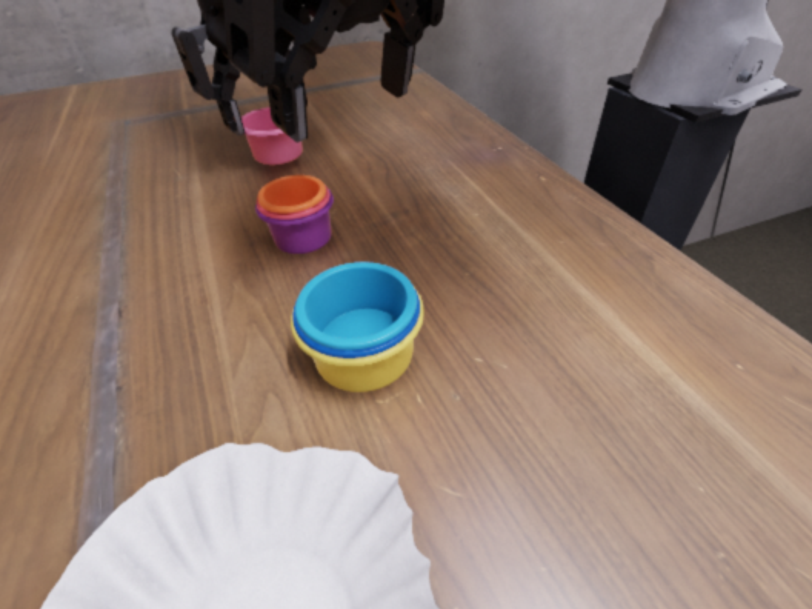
Quick check: width of the light blue cup at x=336, y=303? Answer in inches. Just the number.

3.0

distance from camera to the purple cup at x=296, y=232? Answer in inches. Just the number.

15.3

What's the z-distance of the dark blue cup at x=319, y=348 from the camera? Answer in inches. Just the number.

10.4

which one is more distant the light blue cup at x=336, y=303 or the orange cup at x=282, y=193

orange cup

